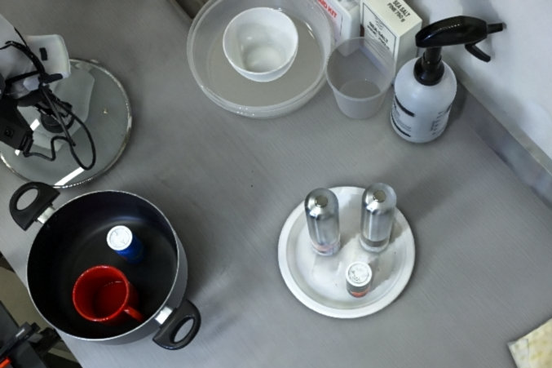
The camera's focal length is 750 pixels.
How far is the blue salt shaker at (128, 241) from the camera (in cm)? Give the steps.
Actual span ≈ 3.8 cm
Opposite edges: (118, 252), (135, 235)
Span in the image = √((135 - 118)² + (252 - 235)²) = 24 px
Distance from the camera = focal length · actual span / span in the image = 750 · 3.8 / 24 = 118.8 cm
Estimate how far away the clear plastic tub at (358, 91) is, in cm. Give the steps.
Actual span ≈ 13.5 cm
Opposite edges: (340, 109), (375, 40)
Span in the image = √((375 - 340)² + (109 - 40)²) = 77 px
Distance from the camera = focal length · actual span / span in the image = 750 · 13.5 / 77 = 131.5 cm
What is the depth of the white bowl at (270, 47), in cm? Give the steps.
Actual span ≈ 13.0 cm
Opposite edges: (222, 44), (298, 44)
Span in the image = 298 - 222 = 76 px
Distance from the camera = focal length · actual span / span in the image = 750 · 13.0 / 76 = 128.3 cm
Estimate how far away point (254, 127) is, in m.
1.352
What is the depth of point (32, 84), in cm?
110.8
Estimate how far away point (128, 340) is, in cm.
120.0
